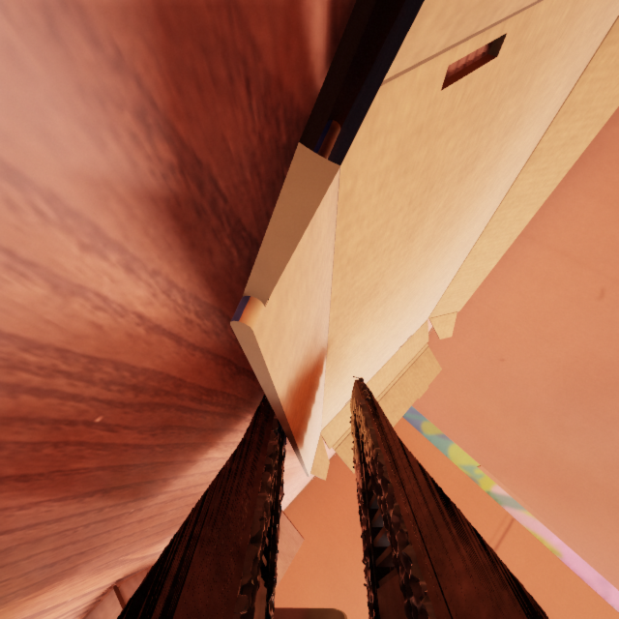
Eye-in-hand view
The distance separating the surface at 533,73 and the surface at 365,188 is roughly 8.6 cm.
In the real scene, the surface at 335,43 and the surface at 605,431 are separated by 56.3 cm, point to point.
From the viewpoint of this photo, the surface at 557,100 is 14.6 cm away.
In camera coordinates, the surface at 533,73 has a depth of 10.0 cm.
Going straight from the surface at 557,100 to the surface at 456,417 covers 70.2 cm.
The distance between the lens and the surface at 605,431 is 39.8 cm.
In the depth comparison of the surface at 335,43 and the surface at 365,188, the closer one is the surface at 335,43.
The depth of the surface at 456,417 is 70.8 cm.
